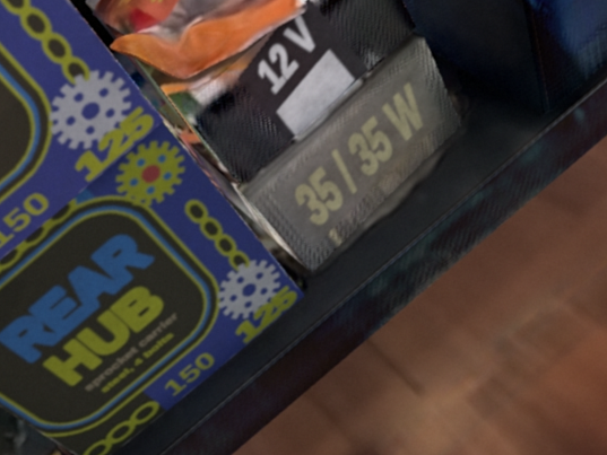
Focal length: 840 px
Tell me how far into the scene the point at 42,445 sits, measured from the camera. Tell me briefly.
Roughly 49cm.

Estimate how far from the lens the point at 532,72 is. Tell me briefly.
49cm or so.

the point at 80,125 or the point at 166,290 nearer to camera
Answer in a sentence.
It looks like the point at 80,125 is nearer.

How far does the camera sit from the point at 225,121? Answer in a sentence.
The depth is 44cm.

